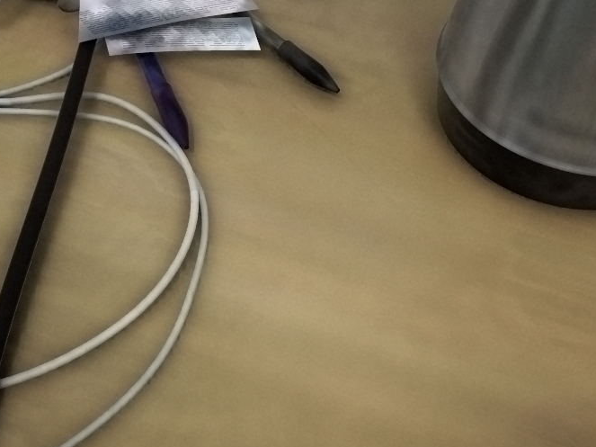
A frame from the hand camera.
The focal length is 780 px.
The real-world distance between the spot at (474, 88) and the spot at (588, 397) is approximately 14 cm.
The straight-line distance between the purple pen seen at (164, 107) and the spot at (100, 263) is 9 cm.
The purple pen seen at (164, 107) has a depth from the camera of 40 cm.
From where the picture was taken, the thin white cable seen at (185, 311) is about 33 cm away.
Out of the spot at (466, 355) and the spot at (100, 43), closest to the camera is the spot at (466, 355).
